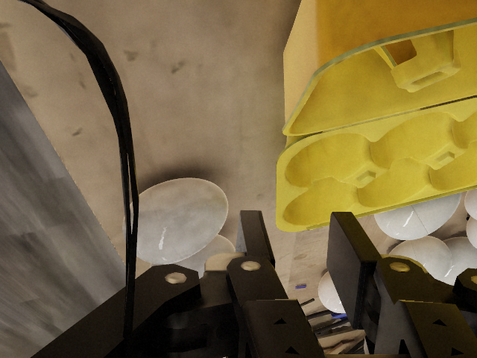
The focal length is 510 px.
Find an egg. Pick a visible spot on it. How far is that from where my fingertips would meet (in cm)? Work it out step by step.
Where the fingertips would meet: at (294, 238), depth ≈ 17.3 cm
Egg: at (180, 206), depth ≈ 26.9 cm
Ahead = object depth − fingertip depth = 26.9 − 17.3 = 9.6 cm
Right of the fingertips ≈ -5.0 cm
Down from the fingertips ≈ -0.5 cm
Straight-line distance = √(ahead² + right² + down²) = √(9.6² + (-5.0)² + (-0.5)²) = 10.8 cm
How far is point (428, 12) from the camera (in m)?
0.140
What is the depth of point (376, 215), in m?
0.363
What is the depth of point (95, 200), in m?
0.294
